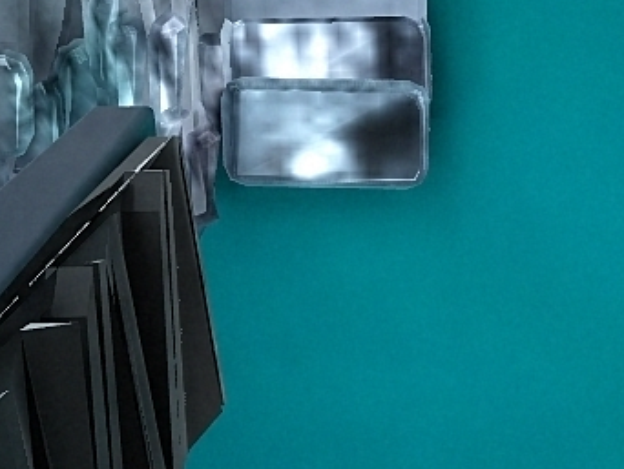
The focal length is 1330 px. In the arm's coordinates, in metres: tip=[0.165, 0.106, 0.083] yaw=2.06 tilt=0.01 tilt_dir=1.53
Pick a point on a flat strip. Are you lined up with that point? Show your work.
Flat strip: pixel (245, 52)
Going straight down, the gripper lands at: (451, 15)
Offset right in the image ~ -0.023 m
Offset up in the image ~ -0.003 m
Image right, in the arm's axes = (cos(yaw), sin(yaw)) = (cos(2.06), sin(2.06)) = (-0.470, 0.883)
Image up, in the arm's axes = (-sin(yaw), cos(yaw)) = (-0.883, -0.470)
Move = offset right * image right + offset up * image up = -0.023 * (-0.470, 0.883) + (-0.003) * (-0.883, -0.470) = (0.013, -0.019) m
Goal = tip + move = (0.165, 0.106) + (0.013, -0.019) = (0.178, 0.087) m
Length of the move = sqrt(0.013**2 + (-0.019)**2) = 0.023 m
Lined up (within 0.02 m)? 0.023 >= 0.02, so no
